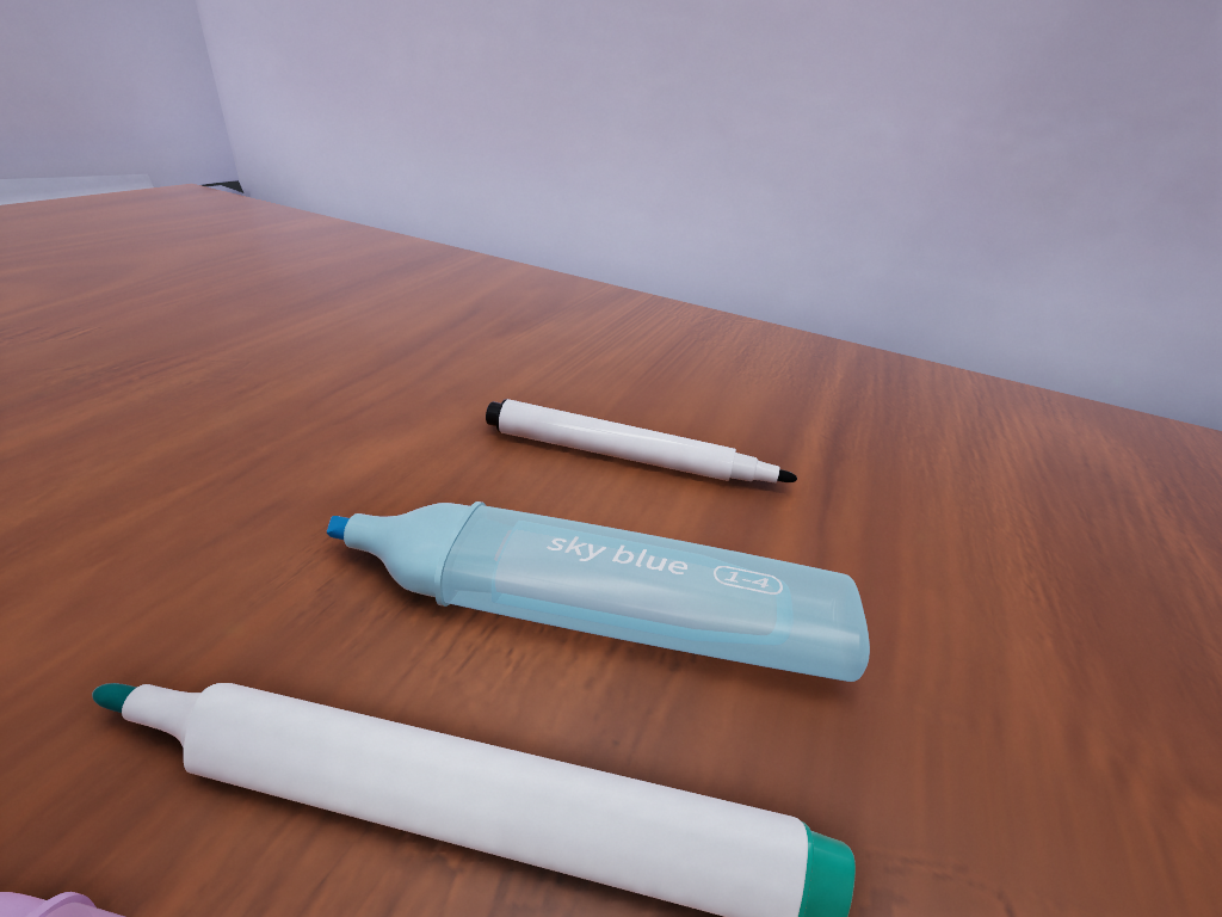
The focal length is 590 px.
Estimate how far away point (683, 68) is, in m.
0.298
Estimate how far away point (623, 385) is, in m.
0.206
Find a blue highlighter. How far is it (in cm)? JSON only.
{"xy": [640, 602], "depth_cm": 10.6}
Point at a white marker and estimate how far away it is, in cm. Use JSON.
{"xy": [549, 819], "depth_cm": 7.7}
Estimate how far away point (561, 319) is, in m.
0.253
